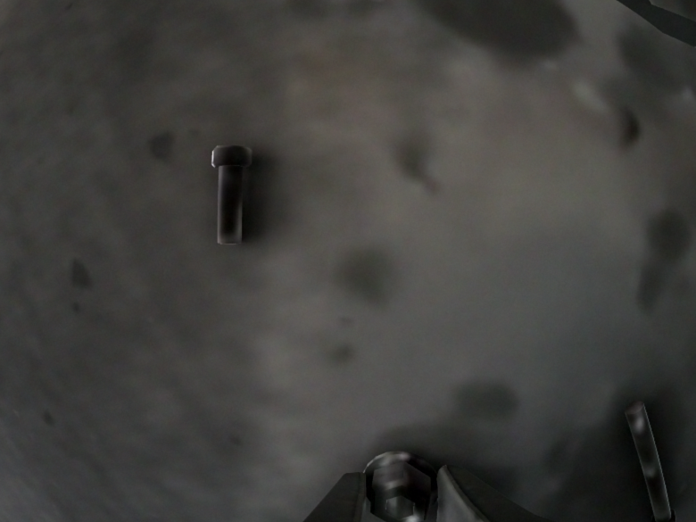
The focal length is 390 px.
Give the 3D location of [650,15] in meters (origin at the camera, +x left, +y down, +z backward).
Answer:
(-0.012, -0.010, -0.010)

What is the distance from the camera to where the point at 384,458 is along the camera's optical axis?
0.259 ft

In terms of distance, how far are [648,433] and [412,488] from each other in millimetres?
62

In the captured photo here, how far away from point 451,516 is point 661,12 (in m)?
0.079

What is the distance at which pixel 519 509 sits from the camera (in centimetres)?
4.9

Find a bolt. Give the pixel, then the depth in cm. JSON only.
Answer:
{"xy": [227, 220], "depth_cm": 7.7}

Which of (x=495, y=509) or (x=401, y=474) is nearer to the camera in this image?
(x=495, y=509)

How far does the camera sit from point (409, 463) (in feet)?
0.259

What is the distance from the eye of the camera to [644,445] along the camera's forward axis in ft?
0.233

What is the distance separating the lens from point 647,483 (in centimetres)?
7.3

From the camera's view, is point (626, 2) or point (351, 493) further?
point (351, 493)

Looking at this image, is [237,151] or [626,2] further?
[237,151]

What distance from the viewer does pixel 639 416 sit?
0.071 m

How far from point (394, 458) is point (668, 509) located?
0.292 ft

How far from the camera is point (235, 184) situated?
7.6 cm

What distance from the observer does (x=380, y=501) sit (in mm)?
72

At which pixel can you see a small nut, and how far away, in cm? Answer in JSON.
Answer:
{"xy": [401, 483], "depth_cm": 7.2}

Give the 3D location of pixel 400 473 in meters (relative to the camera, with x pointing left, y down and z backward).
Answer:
(-0.011, 0.046, -0.075)
